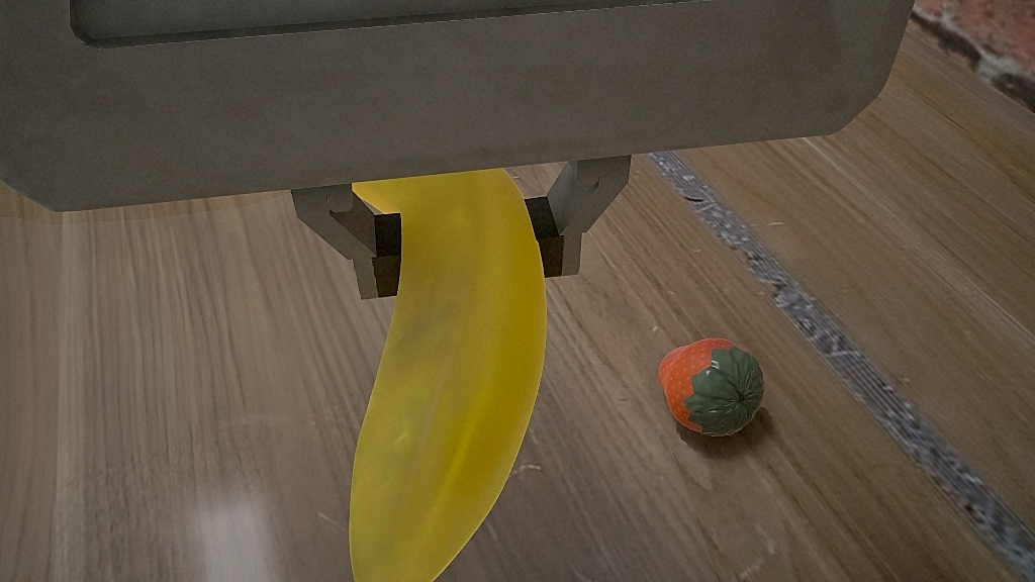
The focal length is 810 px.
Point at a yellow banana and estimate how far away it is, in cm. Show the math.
Location: (462, 331)
Endpoints: (377, 374), (541, 375)
Size in pixels = √((541 - 377)² + (375 - 374)²) = 164 px
True size ≈ 3.7 cm
Distance = focal length · true size / size in pixels = 810 · 3.7 / 164 = 18.3 cm
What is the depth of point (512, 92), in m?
0.174
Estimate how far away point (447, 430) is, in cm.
16.1
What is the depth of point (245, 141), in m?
0.171
